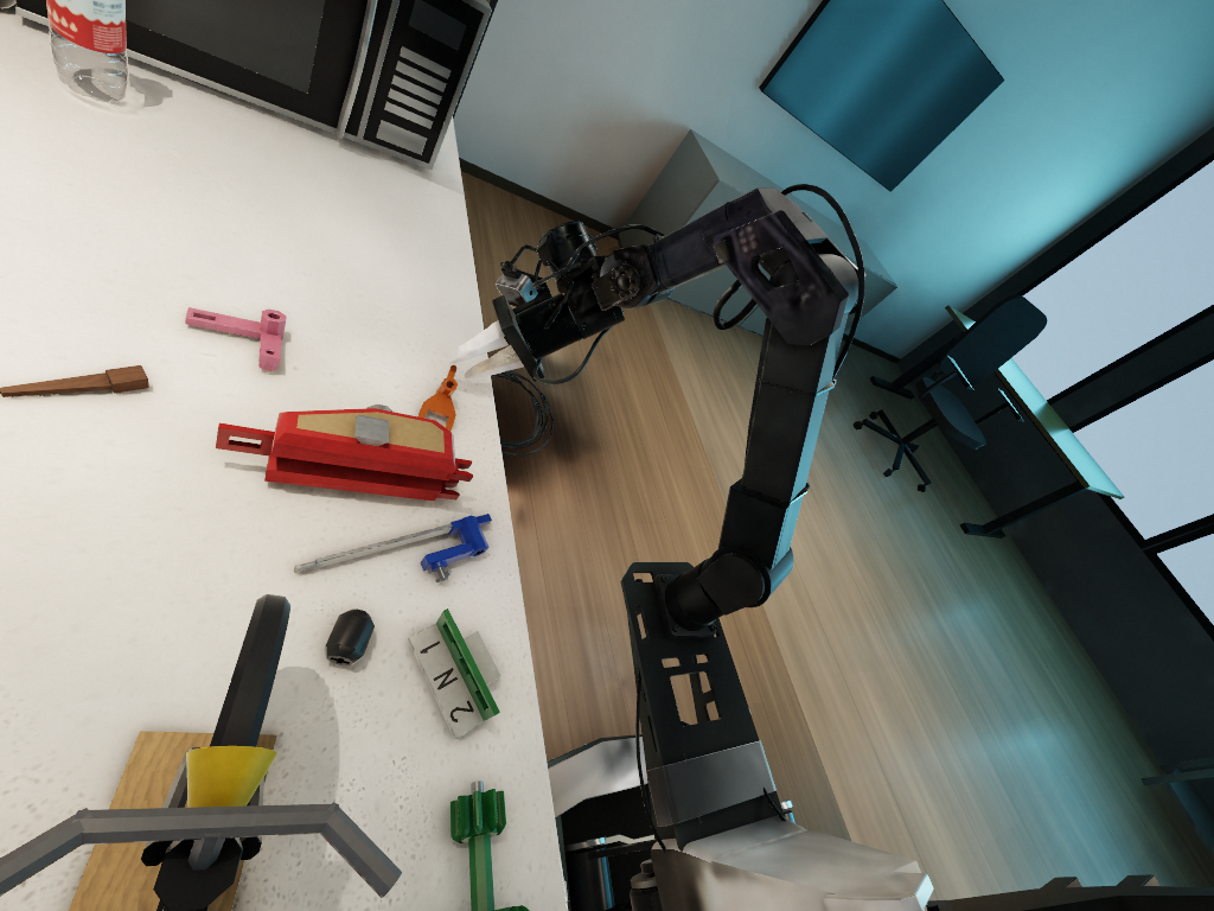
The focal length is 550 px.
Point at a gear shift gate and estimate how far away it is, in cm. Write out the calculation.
Location: (468, 693)
Opposite edges: (435, 622), (484, 721)
Size in pixels = √((484 - 435)² + (721 - 622)²) = 110 px
Real size ≈ 9.6 cm
Distance from the camera = focal length × real size / size in pixels = 550 × 9.6 / 110 = 48.0 cm
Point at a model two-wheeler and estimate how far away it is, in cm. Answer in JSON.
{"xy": [145, 835], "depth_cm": 17.6}
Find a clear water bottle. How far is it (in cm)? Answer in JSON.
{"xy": [98, 58], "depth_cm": 60.0}
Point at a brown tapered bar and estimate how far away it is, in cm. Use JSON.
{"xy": [131, 375], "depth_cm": 47.2}
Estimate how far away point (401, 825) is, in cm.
41.5
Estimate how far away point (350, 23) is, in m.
0.724
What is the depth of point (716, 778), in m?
0.601
